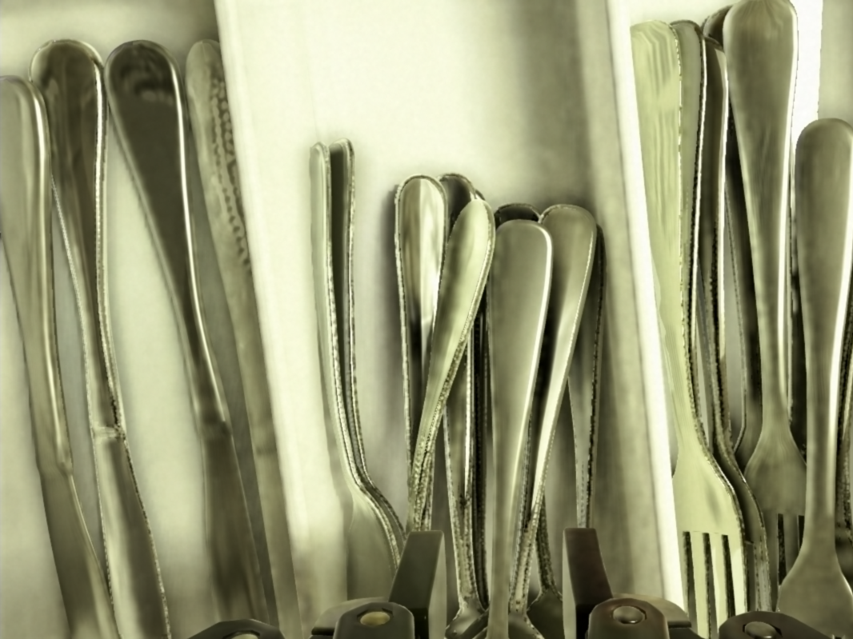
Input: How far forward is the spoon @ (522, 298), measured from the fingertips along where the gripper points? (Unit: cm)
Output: Along the gripper's pointing direction, the spoon @ (522, 298) lies ahead of the fingertips by 5.3 centimeters.
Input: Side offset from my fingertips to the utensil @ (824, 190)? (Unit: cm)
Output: Lining my fingers up with the utensil @ (824, 190) takes a sideways move of 8.8 centimeters right.
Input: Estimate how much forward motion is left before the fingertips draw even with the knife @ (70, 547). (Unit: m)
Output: Only counting the approach direction, the knife @ (70, 547) is forward of the fingertip plane by 0.069 meters.
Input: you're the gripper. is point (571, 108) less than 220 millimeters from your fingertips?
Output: yes
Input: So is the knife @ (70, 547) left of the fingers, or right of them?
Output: The side of the gripper that the knife @ (70, 547) is on is the left.
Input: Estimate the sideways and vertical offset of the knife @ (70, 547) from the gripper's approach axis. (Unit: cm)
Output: To center the knife @ (70, 547) on the tool axis, the gripper moves 13.1 centimeters left and 2.2 centimeters down.
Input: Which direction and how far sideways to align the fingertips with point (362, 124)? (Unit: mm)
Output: Laterally, point (362, 124) lies away from the gripper tips by 42 millimeters left.
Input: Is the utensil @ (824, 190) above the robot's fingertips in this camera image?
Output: Yes.
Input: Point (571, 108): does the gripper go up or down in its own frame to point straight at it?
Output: For pointing at point (571, 108), the required vertical shift in the end effector's frame is up.
